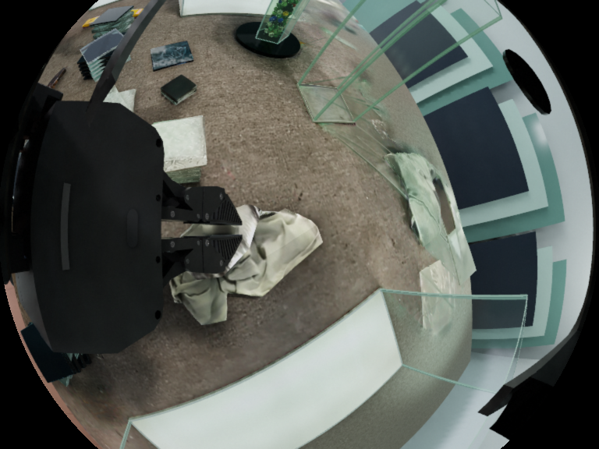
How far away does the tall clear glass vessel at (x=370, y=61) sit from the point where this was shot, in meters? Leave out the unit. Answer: 0.232
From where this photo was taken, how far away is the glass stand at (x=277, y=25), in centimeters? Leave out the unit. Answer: 33.2
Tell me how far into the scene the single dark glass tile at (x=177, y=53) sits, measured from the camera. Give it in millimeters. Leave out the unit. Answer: 285
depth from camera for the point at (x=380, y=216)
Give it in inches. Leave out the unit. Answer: 17.3
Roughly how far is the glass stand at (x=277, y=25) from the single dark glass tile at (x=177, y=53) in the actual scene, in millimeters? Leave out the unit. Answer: 241
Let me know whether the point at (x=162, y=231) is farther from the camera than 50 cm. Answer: no
